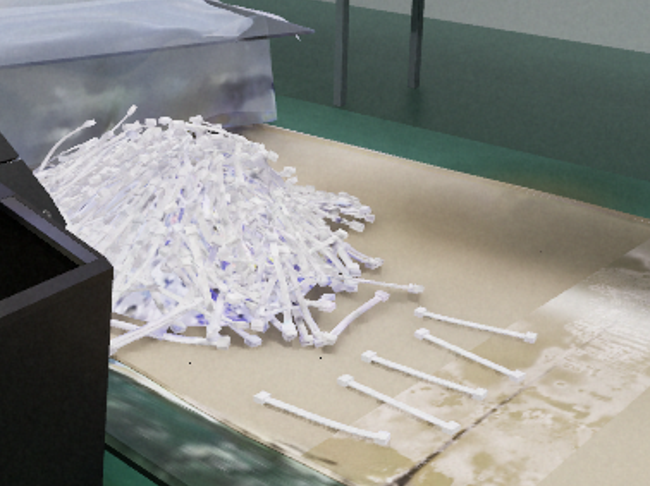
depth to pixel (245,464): 0.447m
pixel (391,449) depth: 0.456m
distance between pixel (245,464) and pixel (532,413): 0.141m
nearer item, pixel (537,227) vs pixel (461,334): pixel (461,334)
